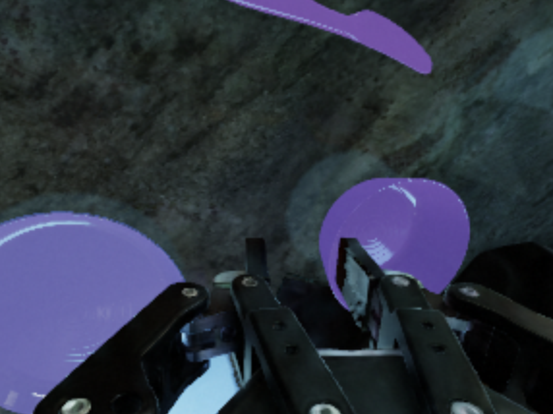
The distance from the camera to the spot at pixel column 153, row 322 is 4 inches.
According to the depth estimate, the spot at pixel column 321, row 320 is 15 inches from the camera.
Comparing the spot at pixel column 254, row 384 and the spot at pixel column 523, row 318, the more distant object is the spot at pixel column 523, row 318.
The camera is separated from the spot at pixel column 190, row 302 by 4 inches.
